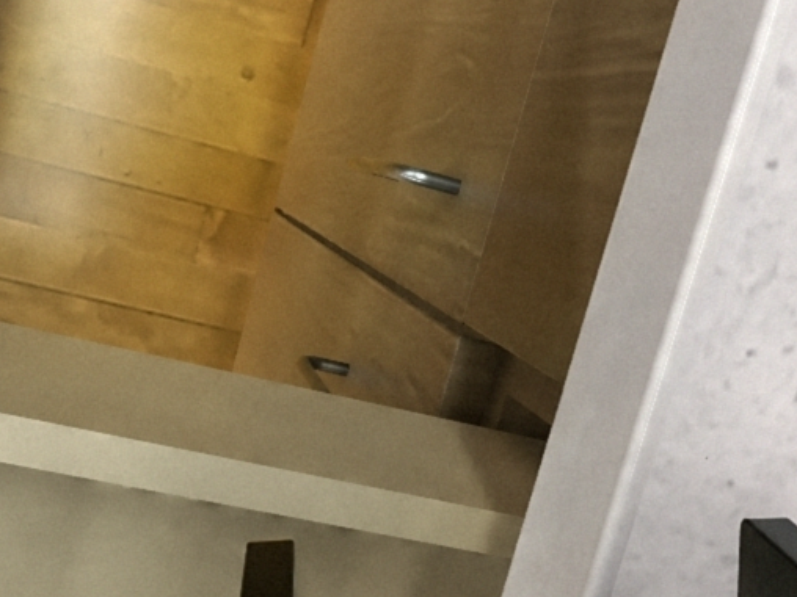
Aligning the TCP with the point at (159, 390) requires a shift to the left.
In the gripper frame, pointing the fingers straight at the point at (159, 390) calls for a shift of 7.4 centimetres left and 1.0 centimetres down.
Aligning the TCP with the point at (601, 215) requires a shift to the right.
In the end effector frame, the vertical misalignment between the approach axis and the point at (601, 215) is 4.1 centimetres up.
